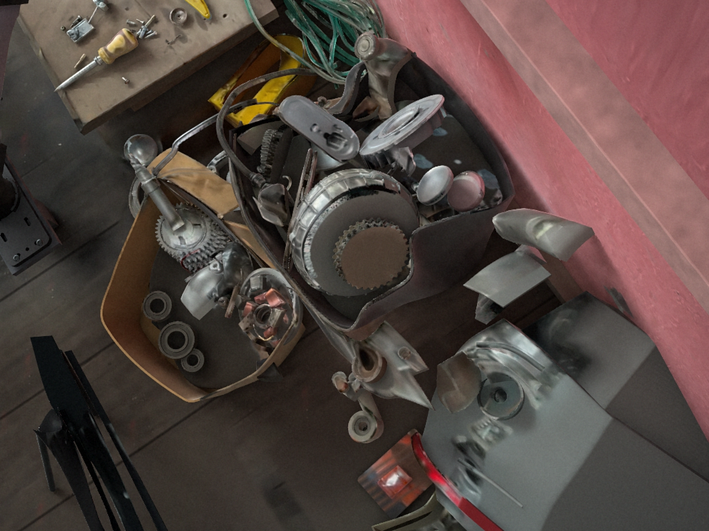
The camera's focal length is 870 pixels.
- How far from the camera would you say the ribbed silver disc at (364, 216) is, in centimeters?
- It's roughly 107 cm from the lens.
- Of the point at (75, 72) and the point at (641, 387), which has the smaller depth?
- The point at (641, 387) is closest.
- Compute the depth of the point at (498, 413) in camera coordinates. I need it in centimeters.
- 114 cm.
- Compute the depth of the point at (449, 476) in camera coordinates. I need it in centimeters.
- It's 119 cm away.
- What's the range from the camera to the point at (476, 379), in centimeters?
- Looks like 115 cm.
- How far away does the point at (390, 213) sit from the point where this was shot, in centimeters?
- Estimated at 109 cm.
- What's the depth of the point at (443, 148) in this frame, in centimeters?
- It's about 121 cm away.
